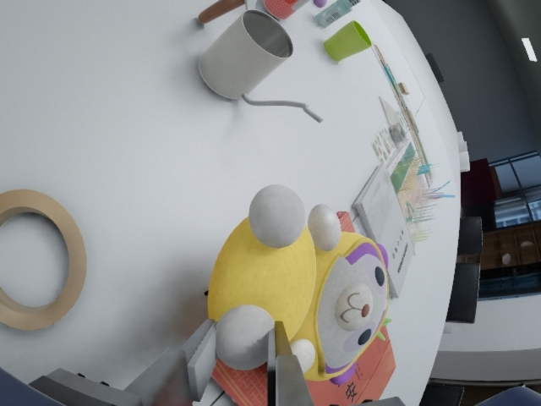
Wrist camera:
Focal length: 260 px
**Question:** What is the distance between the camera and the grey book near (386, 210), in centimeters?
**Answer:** It's 48.0 cm away.

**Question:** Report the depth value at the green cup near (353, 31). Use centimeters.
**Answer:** Roughly 42.9 cm.

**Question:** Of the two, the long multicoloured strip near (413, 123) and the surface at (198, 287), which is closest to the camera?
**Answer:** Looks like the surface at (198, 287).

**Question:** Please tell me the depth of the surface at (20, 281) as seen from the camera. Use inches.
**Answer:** Roughly 4.9 in from the viewpoint.

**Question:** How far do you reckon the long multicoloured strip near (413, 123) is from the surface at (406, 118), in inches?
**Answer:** They're about 2.1 in apart.

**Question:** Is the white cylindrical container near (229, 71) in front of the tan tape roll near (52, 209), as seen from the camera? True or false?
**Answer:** False.

